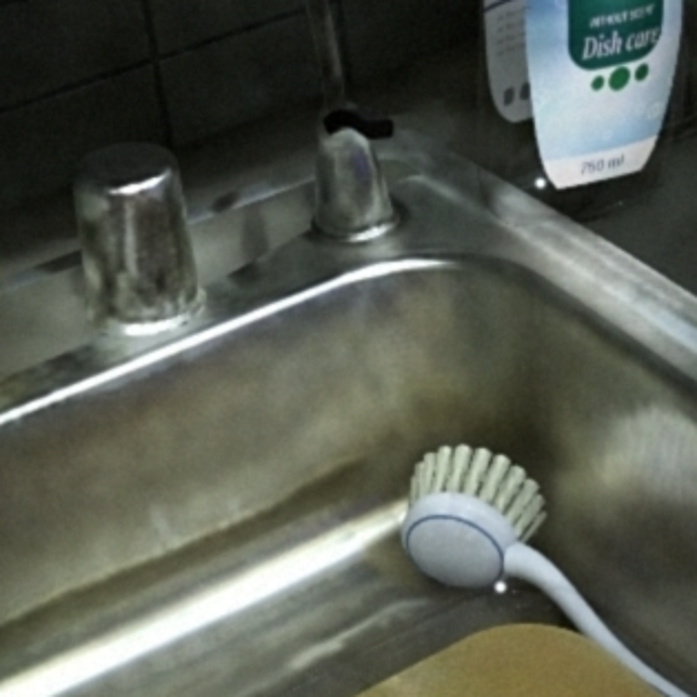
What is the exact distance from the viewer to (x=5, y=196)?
3.096 feet

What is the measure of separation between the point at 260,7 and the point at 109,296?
199mm

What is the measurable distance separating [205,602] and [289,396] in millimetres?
96

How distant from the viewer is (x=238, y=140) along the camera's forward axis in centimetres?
97.9

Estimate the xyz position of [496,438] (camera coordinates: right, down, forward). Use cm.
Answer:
(6.4, 3.9, 89.8)

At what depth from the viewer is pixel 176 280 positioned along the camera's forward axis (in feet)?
2.752

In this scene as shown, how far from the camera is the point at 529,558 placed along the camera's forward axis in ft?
2.808

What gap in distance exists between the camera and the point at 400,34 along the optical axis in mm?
1019

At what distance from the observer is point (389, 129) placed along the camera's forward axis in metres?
0.829

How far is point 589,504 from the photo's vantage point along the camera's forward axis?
2.788 feet

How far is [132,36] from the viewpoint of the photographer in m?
0.942

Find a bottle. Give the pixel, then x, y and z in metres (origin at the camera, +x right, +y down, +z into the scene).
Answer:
(602, 38), at (0.101, -0.124, 0.829)

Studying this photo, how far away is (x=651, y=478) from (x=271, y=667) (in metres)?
0.179

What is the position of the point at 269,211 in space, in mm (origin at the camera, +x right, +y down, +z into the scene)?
(-35, -60, 919)

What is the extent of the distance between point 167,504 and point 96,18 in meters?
0.224
